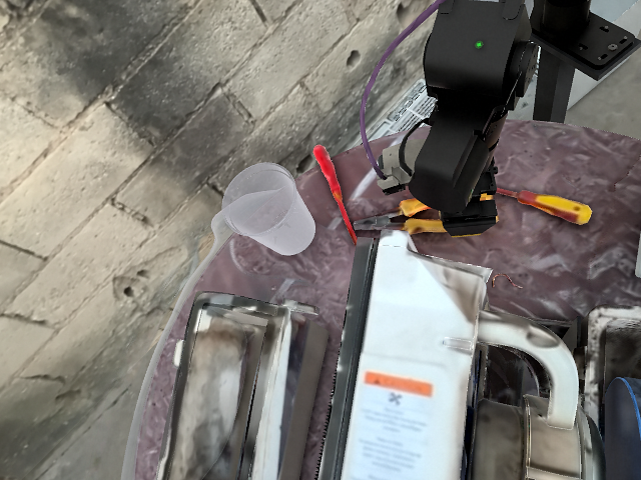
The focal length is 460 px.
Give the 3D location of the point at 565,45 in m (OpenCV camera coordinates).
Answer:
(0.376, -0.299, 0.716)

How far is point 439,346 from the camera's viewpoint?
0.335 metres

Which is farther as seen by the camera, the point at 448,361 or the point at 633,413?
the point at 633,413

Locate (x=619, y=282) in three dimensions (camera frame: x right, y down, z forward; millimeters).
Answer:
(374, 53, 585)

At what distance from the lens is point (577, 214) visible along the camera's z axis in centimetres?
60.8

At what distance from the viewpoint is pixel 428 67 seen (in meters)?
0.394

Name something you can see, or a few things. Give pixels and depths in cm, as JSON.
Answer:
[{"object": "red screwdriver", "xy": [335, 187], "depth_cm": 75.7}, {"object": "translucent plastic cup", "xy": [274, 212], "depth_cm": 78.2}, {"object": "yellow handled pliers", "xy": [409, 210], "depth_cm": 69.0}, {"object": "open rectangular container", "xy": [219, 427], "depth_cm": 62.5}]

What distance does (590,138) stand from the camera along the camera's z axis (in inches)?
26.22

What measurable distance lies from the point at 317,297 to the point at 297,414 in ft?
0.582

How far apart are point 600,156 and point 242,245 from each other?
0.558 metres

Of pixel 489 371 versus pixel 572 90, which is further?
pixel 572 90

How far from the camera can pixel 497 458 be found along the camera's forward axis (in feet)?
1.230

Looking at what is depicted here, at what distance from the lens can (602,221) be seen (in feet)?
2.030

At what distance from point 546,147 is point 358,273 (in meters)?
0.449

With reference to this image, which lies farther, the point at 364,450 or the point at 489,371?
the point at 489,371

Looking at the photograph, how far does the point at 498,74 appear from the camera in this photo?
0.366m

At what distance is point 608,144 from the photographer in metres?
0.654
